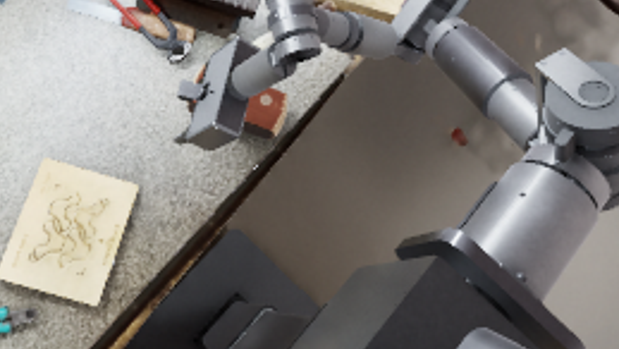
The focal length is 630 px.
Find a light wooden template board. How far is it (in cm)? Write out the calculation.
Pixel: (68, 245)
Opposite edges: (47, 291), (88, 169)
Size in the image = √((88 - 47)² + (291 - 169)²) = 129 px
Real size ≈ 20.5 cm
Depth = focal length × real size / size in the image = 630 × 20.5 / 129 = 100.1 cm
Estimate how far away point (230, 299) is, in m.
1.935
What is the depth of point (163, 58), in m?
1.179
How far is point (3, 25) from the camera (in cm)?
115.2
